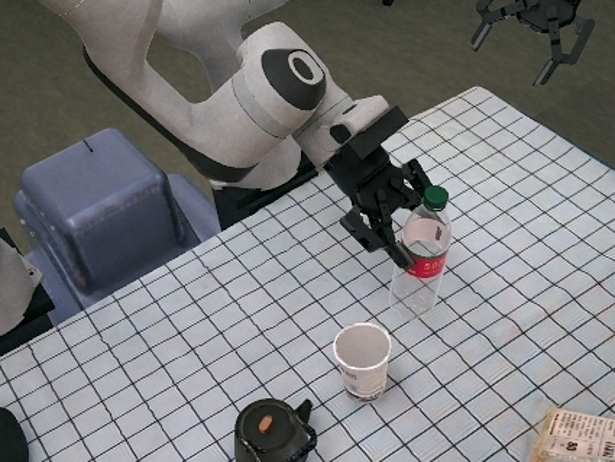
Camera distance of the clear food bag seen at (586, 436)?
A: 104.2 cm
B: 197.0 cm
A

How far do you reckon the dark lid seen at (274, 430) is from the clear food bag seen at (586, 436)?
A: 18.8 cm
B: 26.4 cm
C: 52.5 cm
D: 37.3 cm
D

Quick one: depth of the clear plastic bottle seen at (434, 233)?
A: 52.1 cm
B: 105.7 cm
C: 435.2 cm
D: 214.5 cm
B

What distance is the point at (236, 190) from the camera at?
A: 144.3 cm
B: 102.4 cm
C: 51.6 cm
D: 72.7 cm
A

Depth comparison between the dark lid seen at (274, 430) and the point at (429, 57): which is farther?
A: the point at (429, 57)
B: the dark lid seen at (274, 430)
A

